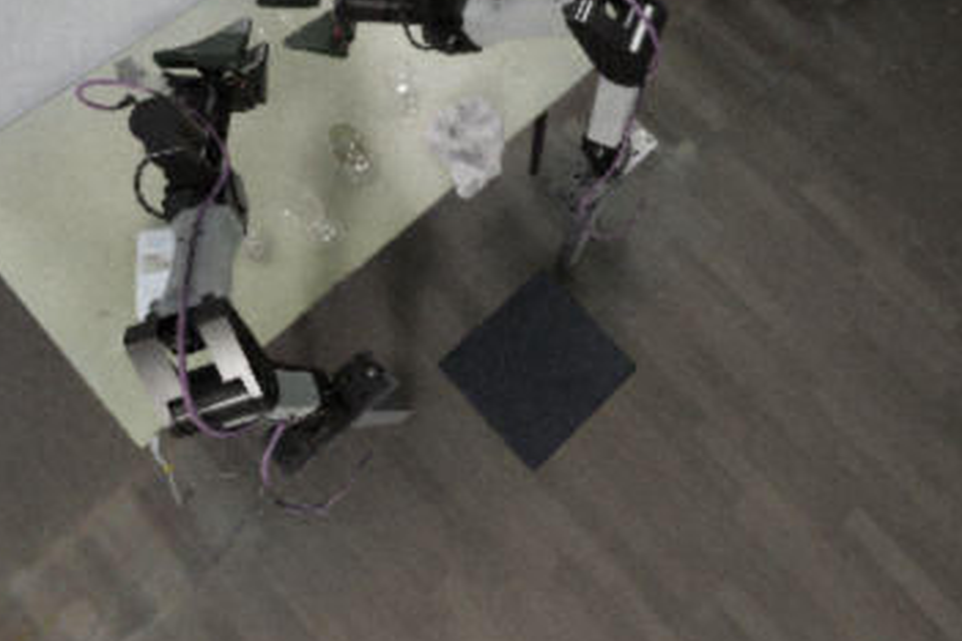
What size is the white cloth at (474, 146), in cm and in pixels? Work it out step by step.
True size ≈ 14.5 cm
Edges: (448, 107), (495, 178)
Size in pixels = √((495 − 448)² + (178 − 107)²) = 85 px
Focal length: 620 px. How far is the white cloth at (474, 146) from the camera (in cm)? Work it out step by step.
Distance = focal length × true size / size in pixels = 620 × 14.5 / 85 = 105.8 cm
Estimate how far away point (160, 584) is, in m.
1.55
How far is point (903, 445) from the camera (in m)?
1.76
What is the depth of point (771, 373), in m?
1.79
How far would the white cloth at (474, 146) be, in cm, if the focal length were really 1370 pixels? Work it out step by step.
Distance = focal length × true size / size in pixels = 1370 × 14.5 / 85 = 233.7 cm
